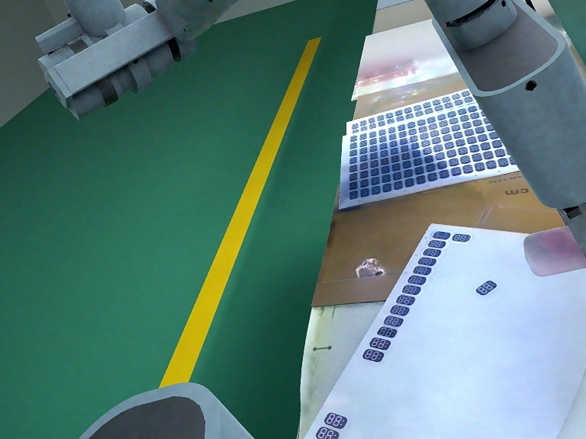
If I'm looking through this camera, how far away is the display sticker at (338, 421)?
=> 1.5 ft.
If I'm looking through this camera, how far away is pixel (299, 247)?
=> 6.4 ft.
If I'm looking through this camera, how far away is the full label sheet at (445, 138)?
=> 2.4 ft.
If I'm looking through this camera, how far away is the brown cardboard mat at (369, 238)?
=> 2.1 ft.
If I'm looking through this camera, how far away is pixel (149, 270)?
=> 7.0 ft.
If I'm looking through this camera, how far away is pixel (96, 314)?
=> 6.6 ft.
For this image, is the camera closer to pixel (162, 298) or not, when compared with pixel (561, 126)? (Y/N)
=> N.
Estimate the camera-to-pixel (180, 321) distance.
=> 6.0 ft.
